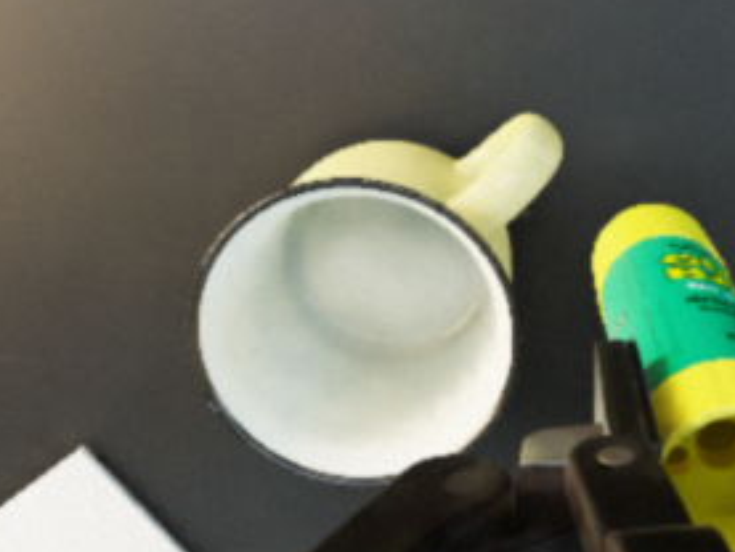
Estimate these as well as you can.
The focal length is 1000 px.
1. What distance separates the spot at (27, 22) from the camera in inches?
14.5
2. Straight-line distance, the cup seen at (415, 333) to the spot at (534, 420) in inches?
2.4
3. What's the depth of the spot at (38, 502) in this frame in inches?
16.8
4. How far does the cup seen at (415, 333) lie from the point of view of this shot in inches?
14.8
